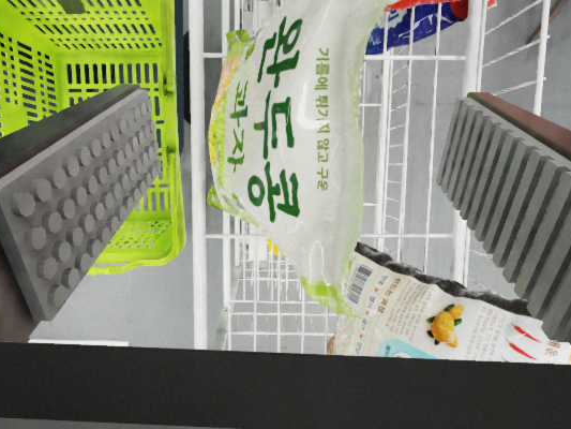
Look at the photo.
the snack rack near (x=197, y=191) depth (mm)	351
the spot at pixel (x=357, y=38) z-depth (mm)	156
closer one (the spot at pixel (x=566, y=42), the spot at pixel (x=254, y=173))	spot at pixel (x=254, y=173)
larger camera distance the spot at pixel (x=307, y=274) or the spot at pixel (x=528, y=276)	spot at pixel (x=307, y=274)
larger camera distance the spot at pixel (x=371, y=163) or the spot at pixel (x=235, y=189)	spot at pixel (x=371, y=163)
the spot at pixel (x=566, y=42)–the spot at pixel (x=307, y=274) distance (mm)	1486
